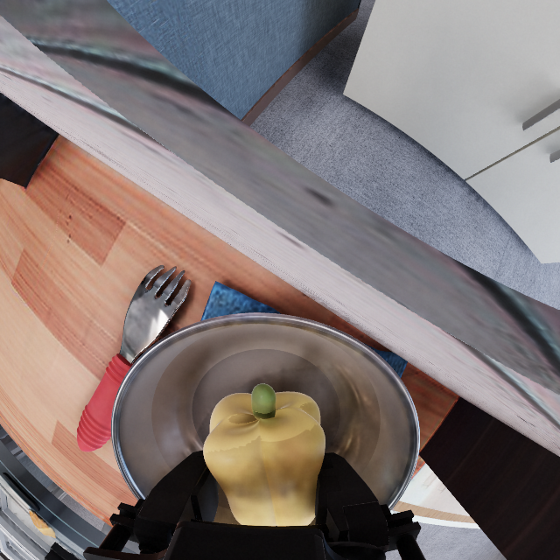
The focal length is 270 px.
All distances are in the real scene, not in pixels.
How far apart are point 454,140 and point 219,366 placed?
768 millimetres

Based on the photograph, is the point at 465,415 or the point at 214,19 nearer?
the point at 465,415

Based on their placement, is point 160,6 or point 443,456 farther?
point 160,6

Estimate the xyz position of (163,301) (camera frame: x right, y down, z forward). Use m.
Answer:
(-0.057, 0.011, 0.126)

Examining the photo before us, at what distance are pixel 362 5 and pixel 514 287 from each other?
129.3 centimetres

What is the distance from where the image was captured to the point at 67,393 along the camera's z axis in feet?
0.433

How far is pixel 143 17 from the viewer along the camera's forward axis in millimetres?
197

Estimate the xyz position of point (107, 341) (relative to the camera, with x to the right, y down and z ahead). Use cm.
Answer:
(-9.9, 3.5, 13.3)

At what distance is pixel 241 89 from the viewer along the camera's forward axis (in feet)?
1.761

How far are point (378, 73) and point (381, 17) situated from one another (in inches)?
6.65

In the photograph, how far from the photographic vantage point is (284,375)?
0.412 ft

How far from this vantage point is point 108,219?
0.134m

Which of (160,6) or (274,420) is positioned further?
(160,6)

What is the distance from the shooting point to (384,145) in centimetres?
70.6

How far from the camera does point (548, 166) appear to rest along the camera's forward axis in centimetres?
37.8

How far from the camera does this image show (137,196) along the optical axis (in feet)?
0.440

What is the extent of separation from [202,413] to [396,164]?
0.805 metres

